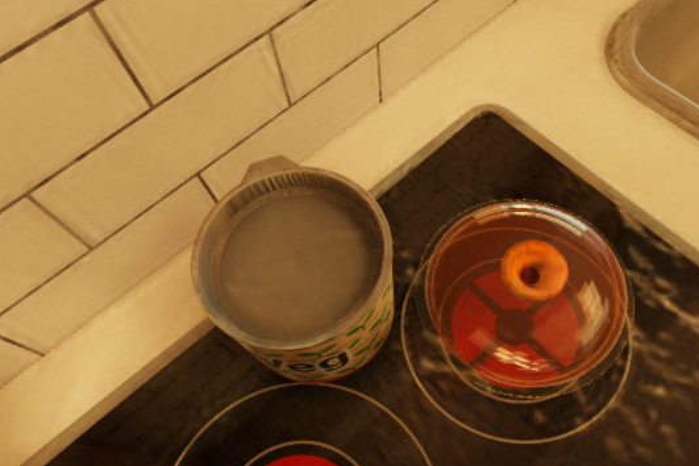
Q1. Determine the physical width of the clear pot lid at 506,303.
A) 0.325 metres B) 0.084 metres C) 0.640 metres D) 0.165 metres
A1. B)

